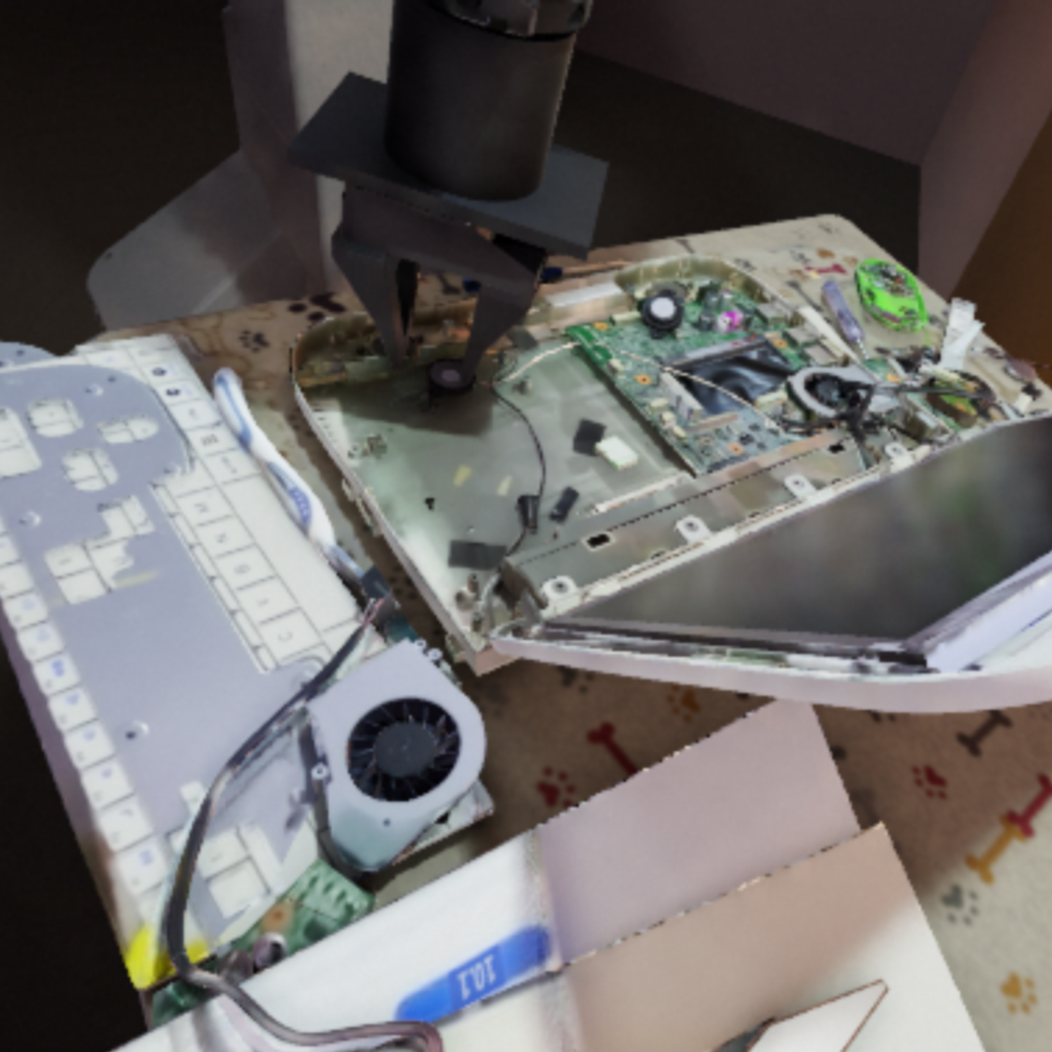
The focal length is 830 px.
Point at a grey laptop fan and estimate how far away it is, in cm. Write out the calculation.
Pixel: (371, 783)
Opposite edges: (325, 799), (472, 701)
Span in pixels = √((472 - 325)² + (799 - 701)²) = 177 px
True span ≈ 4.9 cm
Distance from the camera = focal length × true span / span in pixels = 830 × 4.9 / 177 = 23.0 cm
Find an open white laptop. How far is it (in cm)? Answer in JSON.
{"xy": [800, 555], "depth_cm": 23.3}
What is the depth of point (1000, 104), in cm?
189.5
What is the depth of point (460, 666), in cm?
29.4
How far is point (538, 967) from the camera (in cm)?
20.3
